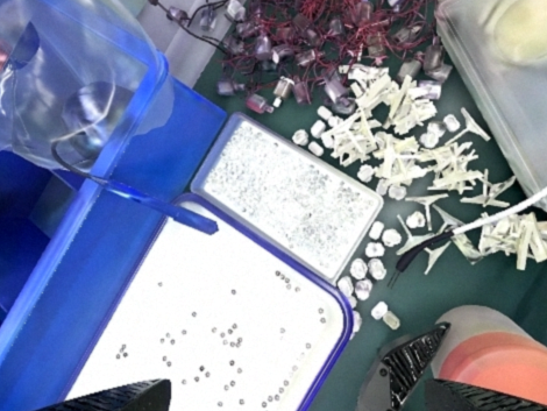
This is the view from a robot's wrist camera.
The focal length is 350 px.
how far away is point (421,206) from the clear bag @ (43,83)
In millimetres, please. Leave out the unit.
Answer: 299
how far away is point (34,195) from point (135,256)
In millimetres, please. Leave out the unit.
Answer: 162
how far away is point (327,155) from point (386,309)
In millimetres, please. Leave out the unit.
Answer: 145
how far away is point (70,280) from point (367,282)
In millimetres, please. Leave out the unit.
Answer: 246
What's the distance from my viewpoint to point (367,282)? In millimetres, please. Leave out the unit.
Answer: 290
